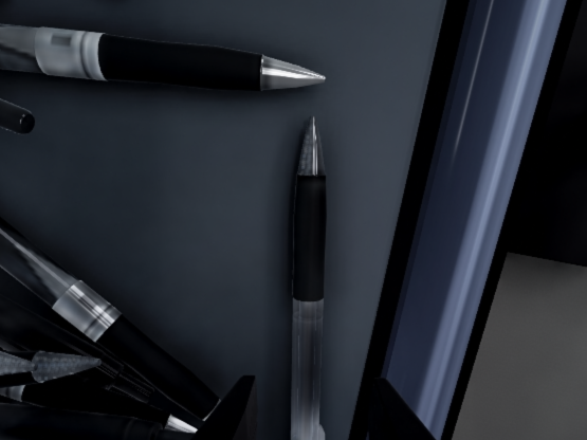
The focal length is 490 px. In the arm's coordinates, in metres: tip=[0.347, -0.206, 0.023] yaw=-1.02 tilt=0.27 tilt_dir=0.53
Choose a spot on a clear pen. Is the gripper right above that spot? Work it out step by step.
Clear pen: pixel (309, 435)
Where the gripper would land: (313, 344)
Gap right in the picture ≈ 0.000 m
Gap up in the picture ≈ -0.031 m
Picture right, in the arm's axes = (cos(yaw), sin(yaw)) = (cos(-1.02), sin(-1.02)) = (0.523, -0.852)
Picture up, in the arm's axes = (-sin(yaw), cos(yaw)) = (0.852, 0.523)
Move = gap right * picture right + gap up * picture up = 0.000 * (0.523, -0.852) + (-0.031) * (0.852, 0.523) = (-0.026, -0.016) m
New position = tip + move = (0.347, -0.206) + (-0.026, -0.016) = (0.321, -0.222) m
Length of the move = sqrt((-0.026)^2 + (-0.016)^2) = 0.031 m
Lined up (within 0.02 m)? 0.031 >= 0.02, so no
